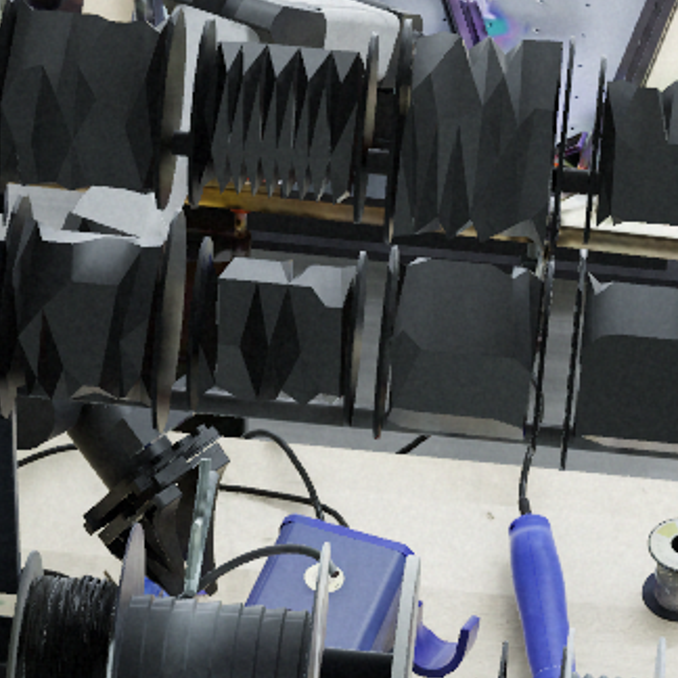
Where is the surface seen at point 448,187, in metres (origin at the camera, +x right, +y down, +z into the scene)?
(0.054, -0.074, 2.000)

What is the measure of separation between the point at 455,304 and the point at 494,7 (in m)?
1.46

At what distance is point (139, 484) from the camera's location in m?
2.88

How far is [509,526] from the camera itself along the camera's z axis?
3.02 meters

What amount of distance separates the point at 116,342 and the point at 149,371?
28mm

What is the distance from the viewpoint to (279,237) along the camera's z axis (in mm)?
4558

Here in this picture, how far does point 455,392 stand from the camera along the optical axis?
2099mm

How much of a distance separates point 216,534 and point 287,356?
96.0cm

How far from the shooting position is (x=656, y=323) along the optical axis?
208.9 centimetres

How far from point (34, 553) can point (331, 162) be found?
0.45 m

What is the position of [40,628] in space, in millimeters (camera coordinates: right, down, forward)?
(-170, 165, 2327)

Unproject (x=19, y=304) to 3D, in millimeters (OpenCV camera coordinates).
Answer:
(-164, -18, 2106)

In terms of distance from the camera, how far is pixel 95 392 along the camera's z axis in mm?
2174

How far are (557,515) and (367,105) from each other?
1.12 metres

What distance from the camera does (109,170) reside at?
6.597 ft

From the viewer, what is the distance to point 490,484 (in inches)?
122.22

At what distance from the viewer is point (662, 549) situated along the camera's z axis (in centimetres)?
298.5

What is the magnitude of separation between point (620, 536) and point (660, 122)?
3.618 ft
